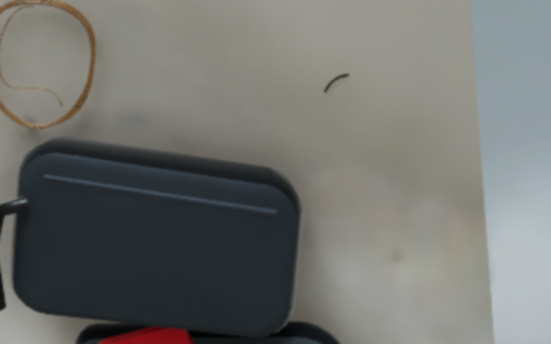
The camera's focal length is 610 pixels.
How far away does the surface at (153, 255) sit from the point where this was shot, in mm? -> 133 mm
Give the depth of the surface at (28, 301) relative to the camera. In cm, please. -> 13.4 cm
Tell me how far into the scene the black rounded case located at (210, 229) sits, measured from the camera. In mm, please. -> 133 mm
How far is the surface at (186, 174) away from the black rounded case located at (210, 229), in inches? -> 0.5 in
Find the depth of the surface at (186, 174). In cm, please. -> 13.1 cm
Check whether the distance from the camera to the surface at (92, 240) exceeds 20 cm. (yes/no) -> no
